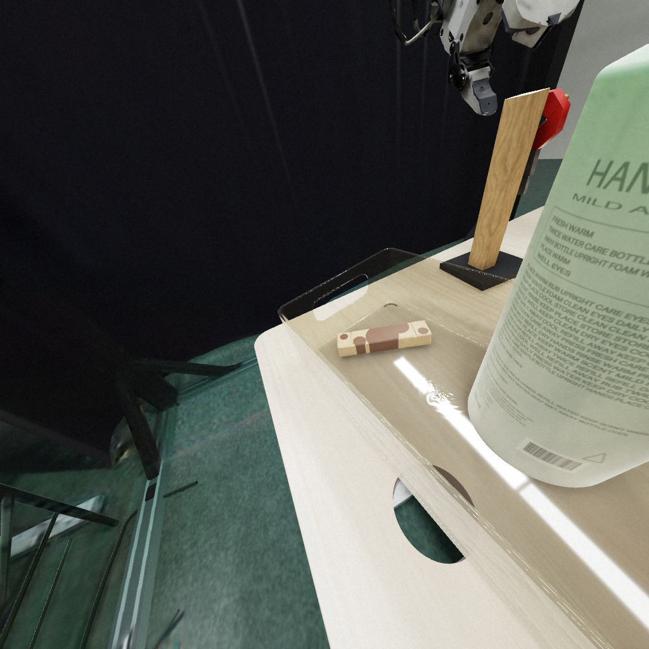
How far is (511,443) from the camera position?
129 millimetres

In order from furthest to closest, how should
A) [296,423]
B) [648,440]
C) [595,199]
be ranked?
[296,423]
[648,440]
[595,199]

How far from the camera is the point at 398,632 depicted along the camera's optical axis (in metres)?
0.109

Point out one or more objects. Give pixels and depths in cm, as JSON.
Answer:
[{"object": "spotted rectangular block", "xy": [388, 336], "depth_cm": 22.8}, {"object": "wooden post", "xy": [490, 261], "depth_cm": 28.6}]

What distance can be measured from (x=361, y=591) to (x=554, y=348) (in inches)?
6.25

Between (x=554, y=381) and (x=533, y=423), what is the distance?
0.034 m

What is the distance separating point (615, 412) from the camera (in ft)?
0.268

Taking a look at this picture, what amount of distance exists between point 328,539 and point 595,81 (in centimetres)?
23.3

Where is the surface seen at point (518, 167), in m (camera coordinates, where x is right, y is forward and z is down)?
(0.196, 0.220, -0.158)

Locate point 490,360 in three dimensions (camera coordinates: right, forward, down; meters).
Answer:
(0.098, 0.128, 0.021)

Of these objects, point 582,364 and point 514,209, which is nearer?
point 582,364

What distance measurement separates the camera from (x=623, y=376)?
7.3 centimetres

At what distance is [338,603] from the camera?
4.71 inches

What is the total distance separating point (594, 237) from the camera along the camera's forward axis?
64 mm

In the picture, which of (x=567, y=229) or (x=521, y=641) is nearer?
(x=567, y=229)

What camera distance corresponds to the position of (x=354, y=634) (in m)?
0.111

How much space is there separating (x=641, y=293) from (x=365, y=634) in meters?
0.185

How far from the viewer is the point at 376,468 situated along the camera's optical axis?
0.162m
